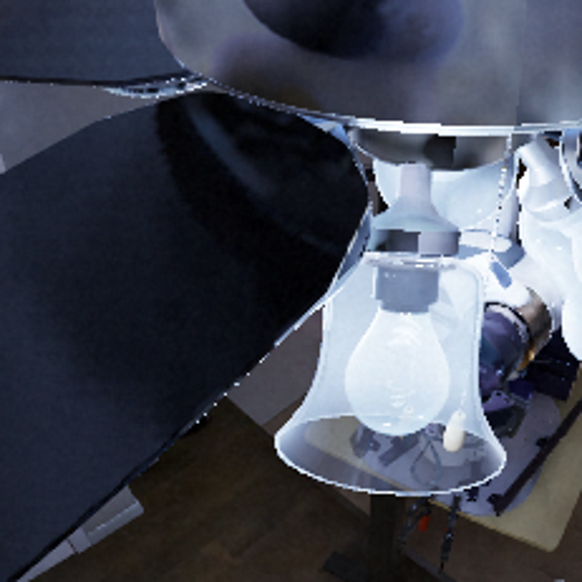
What's the depth of the ceiling fan at [396, 376] in this frame? [millimeters] Leave out the unit.
307
what's the real distance pixel [109, 449] to the ceiling fan at [396, 376]
[millimeters] Leave out the unit.
161
Not the pixel distance, the real one: how far is pixel [187, 260] from pixel [238, 558]? [millimeters] Leave out the unit.
2333
Kindly provide the distance between pixel [359, 545] and pixel [137, 71]. [millimeters] Leave out the unit.
2267
Looking at this photo, what's the depth of pixel [238, 558]? [millimeters] Leave out the unit.
2326
What's the depth of pixel [359, 545] in this frame? [millimeters] Leave out the unit.
2337
Measure the straight-line distance from pixel [13, 51] to pixel [530, 396]. [millimeters] Leave out the unit.
1573
